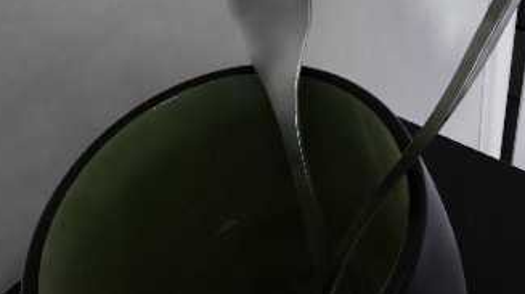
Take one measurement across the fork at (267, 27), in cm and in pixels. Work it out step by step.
True span: about 2.2 cm
Edge pixels: (237, 38), (313, 12)
Apparent span = sqrt((313 - 237)^2 + (38 - 12)^2) = 80 px
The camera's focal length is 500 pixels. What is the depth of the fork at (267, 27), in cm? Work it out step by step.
Depth = focal length * true span / apparent span = 500 * 2.2 / 80 = 13.8 cm
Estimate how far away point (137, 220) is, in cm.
15.4
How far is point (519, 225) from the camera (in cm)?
20.9
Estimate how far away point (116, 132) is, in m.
0.13
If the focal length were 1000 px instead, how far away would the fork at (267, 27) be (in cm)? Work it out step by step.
Depth = focal length * true span / apparent span = 1000 * 2.2 / 80 = 27.5 cm
